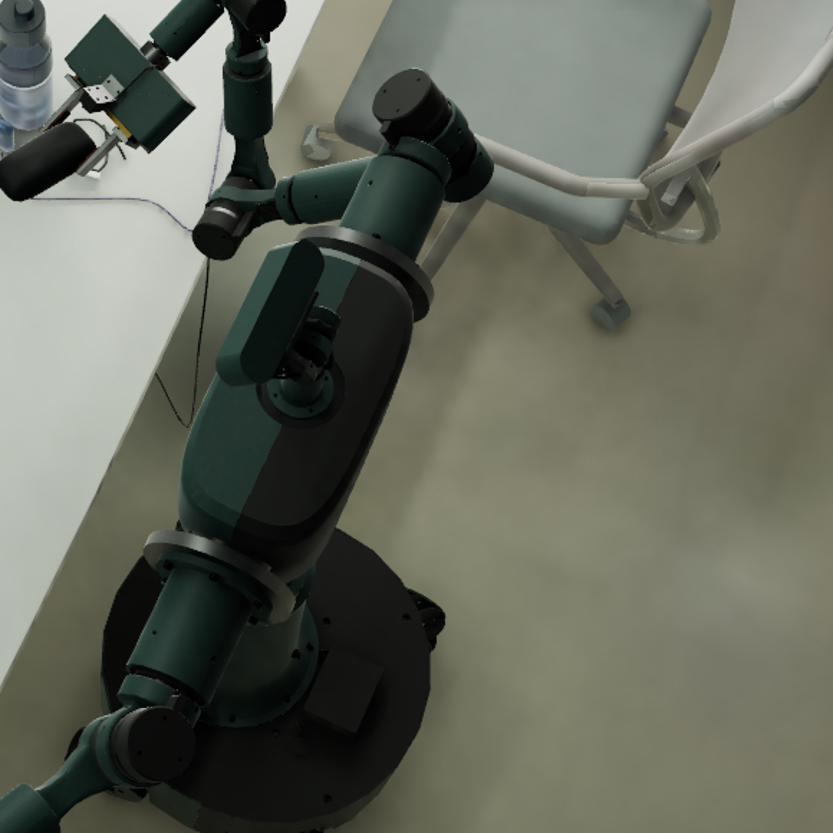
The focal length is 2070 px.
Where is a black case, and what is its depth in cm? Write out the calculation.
Pixel: (12, 174)
Edges: (0, 188), (88, 135)
Apparent size = √((88 - 0)² + (188 - 135)²) = 103 px
True size ≈ 12.8 cm
Depth = focal length × true size / apparent size = 2070 × 12.8 / 103 = 257.2 cm
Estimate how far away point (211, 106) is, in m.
2.844
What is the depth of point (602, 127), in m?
3.187
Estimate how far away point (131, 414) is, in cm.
268.8
